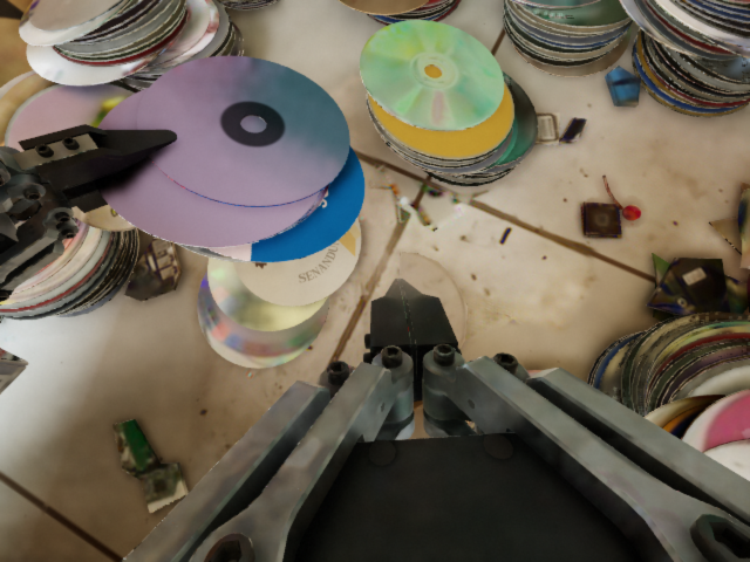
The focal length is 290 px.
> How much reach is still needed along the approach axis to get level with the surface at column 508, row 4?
About 23.9 centimeters.
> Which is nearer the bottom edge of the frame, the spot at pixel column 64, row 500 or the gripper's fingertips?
The spot at pixel column 64, row 500.
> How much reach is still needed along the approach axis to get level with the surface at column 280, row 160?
About 6.3 centimeters.
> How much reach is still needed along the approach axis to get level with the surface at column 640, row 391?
About 2.9 centimeters.
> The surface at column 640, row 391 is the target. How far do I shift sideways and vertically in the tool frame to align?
Right by 17.5 centimeters and down by 9.8 centimeters.
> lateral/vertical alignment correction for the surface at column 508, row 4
Right by 11.6 centimeters and up by 18.3 centimeters.
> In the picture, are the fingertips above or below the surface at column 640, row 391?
Above.
